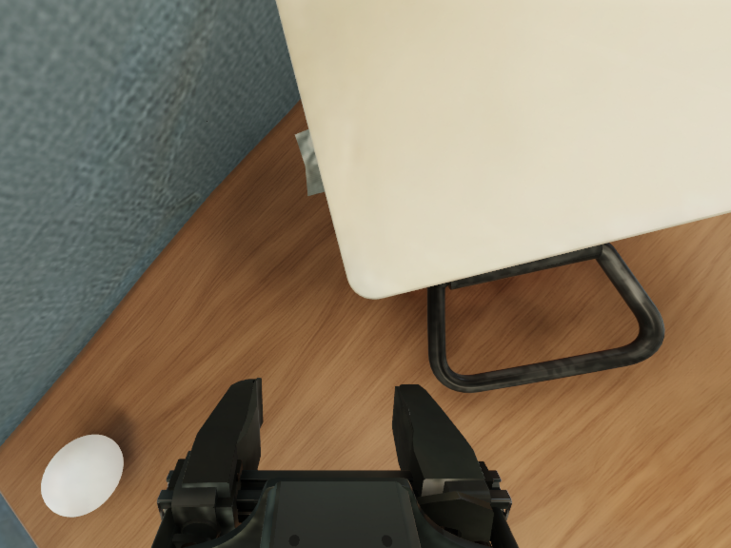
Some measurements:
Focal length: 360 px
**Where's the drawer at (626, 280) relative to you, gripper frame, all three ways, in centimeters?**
right by 12.9, up by 4.1 and forward by 2.7

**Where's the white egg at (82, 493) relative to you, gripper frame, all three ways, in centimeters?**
left by 14.3, down by 9.7 and forward by 2.9

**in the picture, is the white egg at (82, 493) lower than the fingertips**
yes

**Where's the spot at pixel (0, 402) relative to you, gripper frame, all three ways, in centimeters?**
left by 22.7, down by 7.6 and forward by 8.1

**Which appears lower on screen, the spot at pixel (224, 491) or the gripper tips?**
the spot at pixel (224, 491)

